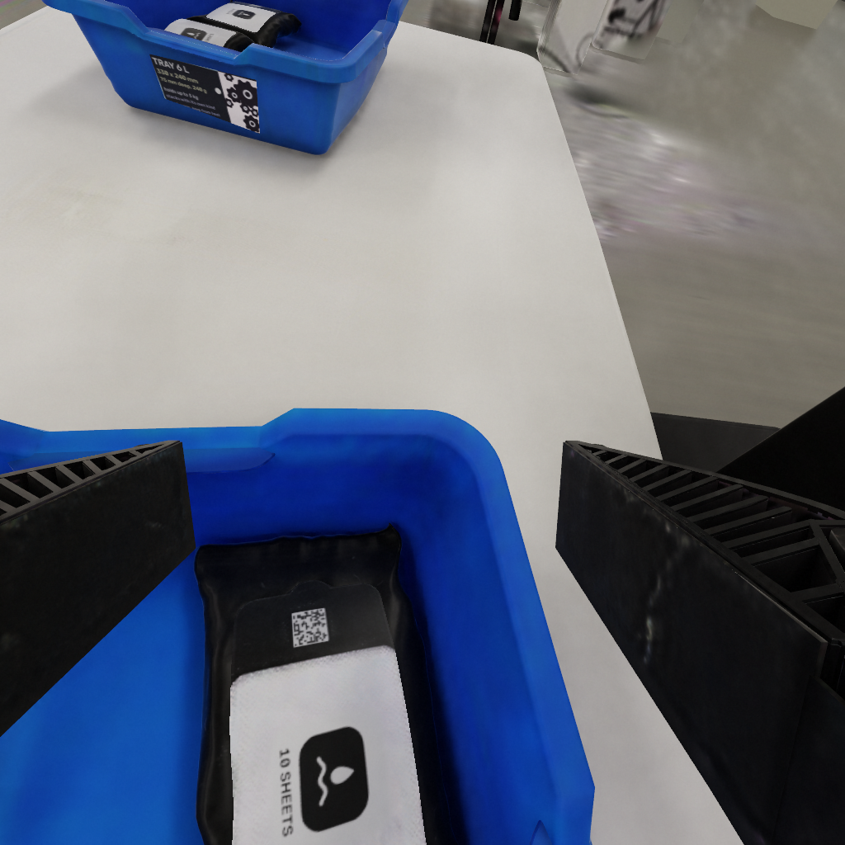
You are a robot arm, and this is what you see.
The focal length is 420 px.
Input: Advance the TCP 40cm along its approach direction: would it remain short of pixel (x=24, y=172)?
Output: nope
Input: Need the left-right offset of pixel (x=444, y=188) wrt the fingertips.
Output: right by 3.1cm
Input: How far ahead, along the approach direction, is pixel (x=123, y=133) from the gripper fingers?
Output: approx. 29.9cm
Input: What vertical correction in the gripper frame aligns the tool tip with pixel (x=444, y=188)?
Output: up by 16.6cm
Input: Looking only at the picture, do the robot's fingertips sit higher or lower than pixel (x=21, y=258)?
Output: lower
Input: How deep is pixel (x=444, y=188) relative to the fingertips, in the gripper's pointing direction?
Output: approx. 33.5cm
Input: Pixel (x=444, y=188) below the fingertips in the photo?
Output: nope
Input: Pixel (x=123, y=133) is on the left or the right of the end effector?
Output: left
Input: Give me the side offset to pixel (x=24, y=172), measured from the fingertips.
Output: left by 28.1cm
